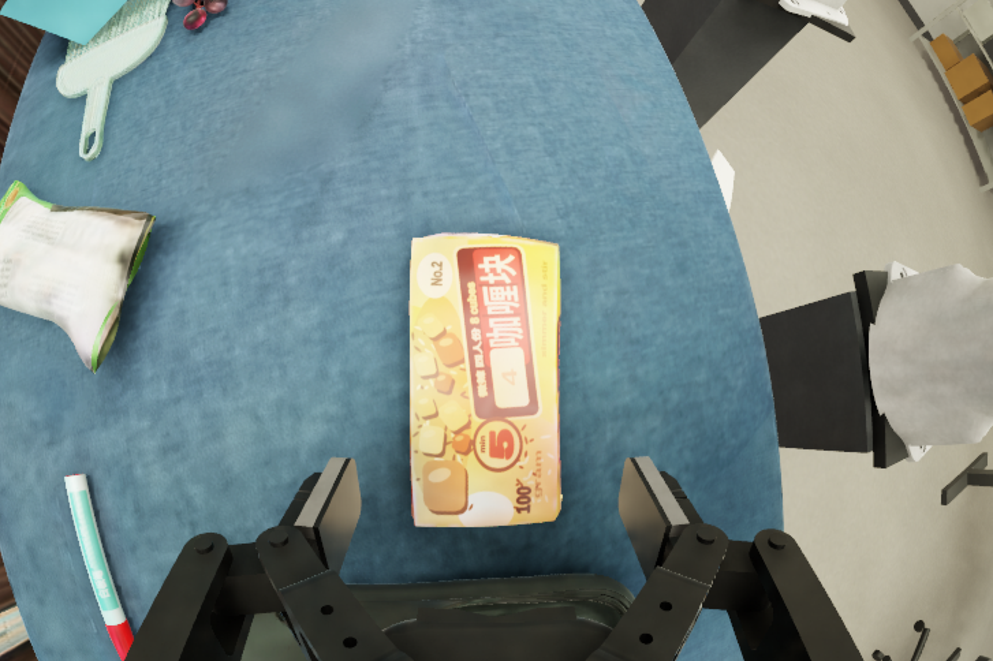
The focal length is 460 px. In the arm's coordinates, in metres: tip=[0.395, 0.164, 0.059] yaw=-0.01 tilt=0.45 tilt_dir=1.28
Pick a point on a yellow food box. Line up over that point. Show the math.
Yellow food box: pixel (478, 353)
Spot straight below the gripper: (465, 450)
Error right in the picture: about 0.007 m
Error up in the picture: about 0.049 m
Picture right, in the arm's axes = (cos(yaw), sin(yaw)) = (cos(-0.01), sin(-0.01)) = (1.000, -0.010)
Picture up, in the arm's axes = (-sin(yaw), cos(yaw)) = (0.010, 1.000)
Move = error right * picture right + error up * picture up = 0.007 * (1.000, -0.010) + 0.049 * (0.010, 1.000) = (0.007, 0.049) m
New position = tip + move = (0.395, 0.164) + (0.007, 0.049) = (0.402, 0.213) m
Length of the move = sqrt(0.007^2 + 0.049^2) = 0.049 m
Lined up before moving (within 0.02 m)? 0.049 >= 0.02, so no
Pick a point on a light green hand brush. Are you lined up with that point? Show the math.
Light green hand brush: pixel (90, 71)
Spot straight below the gripper: (465, 450)
Error right in the picture: about -0.314 m
Error up in the picture: about 0.276 m
Picture right, in the arm's axes = (cos(yaw), sin(yaw)) = (cos(-0.01), sin(-0.01)) = (1.000, -0.010)
Picture up, in the arm's axes = (-sin(yaw), cos(yaw)) = (0.010, 1.000)
Move = error right * picture right + error up * picture up = -0.314 * (1.000, -0.010) + 0.276 * (0.010, 1.000) = (-0.311, 0.279) m
New position = tip + move = (0.395, 0.164) + (-0.311, 0.279) = (0.084, 0.443) m
Length of the move = sqrt((-0.311)^2 + 0.279^2) = 0.418 m
Lined up (within 0.02 m)? 0.418 >= 0.02, so no
